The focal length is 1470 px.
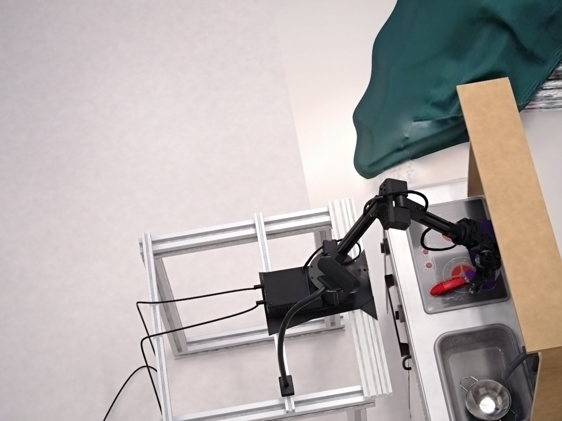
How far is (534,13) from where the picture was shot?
416.9 cm

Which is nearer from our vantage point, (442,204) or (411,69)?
(442,204)

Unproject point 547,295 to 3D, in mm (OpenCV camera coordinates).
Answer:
(502, 161, 2768)

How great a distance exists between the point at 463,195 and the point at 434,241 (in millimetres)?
143

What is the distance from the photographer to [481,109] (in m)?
3.003

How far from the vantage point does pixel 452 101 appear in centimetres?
404.2

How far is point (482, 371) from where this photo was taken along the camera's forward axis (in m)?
3.214

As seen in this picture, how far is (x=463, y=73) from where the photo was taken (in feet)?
13.359

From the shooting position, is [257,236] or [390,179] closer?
[390,179]

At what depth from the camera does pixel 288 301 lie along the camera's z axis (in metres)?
3.154

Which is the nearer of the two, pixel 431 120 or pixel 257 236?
pixel 257 236

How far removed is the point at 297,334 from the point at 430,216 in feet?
2.989

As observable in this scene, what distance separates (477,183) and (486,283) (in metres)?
0.261

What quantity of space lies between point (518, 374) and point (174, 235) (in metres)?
0.837

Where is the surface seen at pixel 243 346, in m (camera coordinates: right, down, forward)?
(-0.099, 0.354, 3.811)

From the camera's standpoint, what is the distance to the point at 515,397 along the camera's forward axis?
124.98 inches

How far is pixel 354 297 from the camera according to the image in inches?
126.31

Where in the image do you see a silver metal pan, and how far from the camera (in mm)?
[483, 404], 3170 mm
